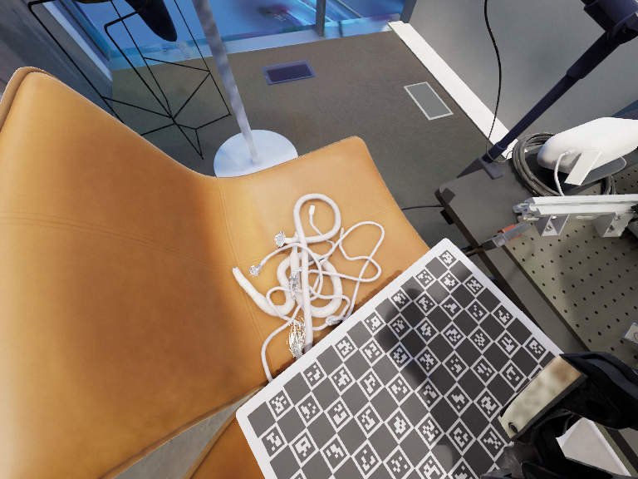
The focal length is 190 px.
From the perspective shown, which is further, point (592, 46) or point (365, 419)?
point (592, 46)

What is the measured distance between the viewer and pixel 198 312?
0.796ft

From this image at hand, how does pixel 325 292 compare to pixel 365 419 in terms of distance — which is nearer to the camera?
pixel 365 419

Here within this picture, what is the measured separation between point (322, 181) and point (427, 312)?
36.7 centimetres

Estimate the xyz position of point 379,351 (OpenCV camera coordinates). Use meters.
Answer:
(0.062, 0.116, 0.195)

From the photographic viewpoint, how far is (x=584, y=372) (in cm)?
8.0

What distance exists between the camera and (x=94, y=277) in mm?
152

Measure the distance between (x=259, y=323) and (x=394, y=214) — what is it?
38.0 centimetres

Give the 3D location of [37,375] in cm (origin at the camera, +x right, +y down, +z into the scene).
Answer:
(-15.8, 7.7, 10.6)

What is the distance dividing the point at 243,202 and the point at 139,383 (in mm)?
354

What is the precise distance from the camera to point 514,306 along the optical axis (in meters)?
0.21

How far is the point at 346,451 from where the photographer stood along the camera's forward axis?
0.17 metres

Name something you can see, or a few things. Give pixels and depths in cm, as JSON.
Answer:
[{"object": "medium white cord", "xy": [252, 270], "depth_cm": 38.3}, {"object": "black wire-legged seat", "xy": [88, 1], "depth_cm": 68.2}, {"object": "long white cord", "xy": [333, 321], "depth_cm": 34.5}, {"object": "thick white rope", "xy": [254, 294], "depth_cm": 34.5}]

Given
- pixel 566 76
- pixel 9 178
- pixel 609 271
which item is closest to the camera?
pixel 9 178

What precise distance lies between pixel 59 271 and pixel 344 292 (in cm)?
35.1

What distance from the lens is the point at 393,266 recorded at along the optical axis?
0.41 meters

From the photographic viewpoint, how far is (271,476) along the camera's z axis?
0.535ft

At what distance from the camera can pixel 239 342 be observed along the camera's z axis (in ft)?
0.92
